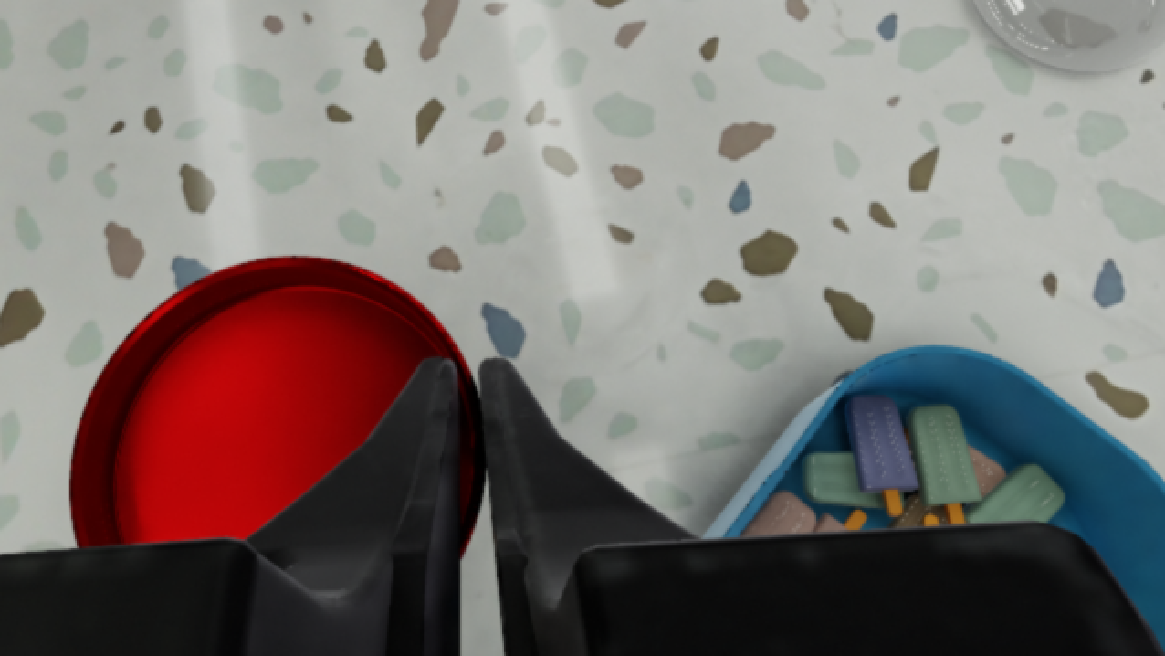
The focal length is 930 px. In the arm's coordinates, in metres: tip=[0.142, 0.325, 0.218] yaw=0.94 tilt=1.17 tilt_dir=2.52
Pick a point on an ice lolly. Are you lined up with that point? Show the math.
Ice lolly: at (862, 417)
Spot straight below the gripper: (495, 443)
Gap right in the picture ≈ 0.108 m
Gap up in the picture ≈ -0.002 m
Picture right, in the arm's axes = (cos(yaw), sin(yaw)) = (cos(0.94), sin(0.94)) = (0.590, 0.808)
Picture up, in the arm's axes = (-sin(yaw), cos(yaw)) = (-0.808, 0.590)
Move = gap right * picture right + gap up * picture up = 0.108 * (0.590, 0.808) + (-0.002) * (-0.808, 0.590) = (0.065, 0.086) m
Target = tip + move = (0.142, 0.325) + (0.065, 0.086) = (0.207, 0.411) m
Length of the move = sqrt(0.065^2 + 0.086^2) = 0.108 m
Lined up (within 0.02 m)? 0.108 >= 0.02, so no
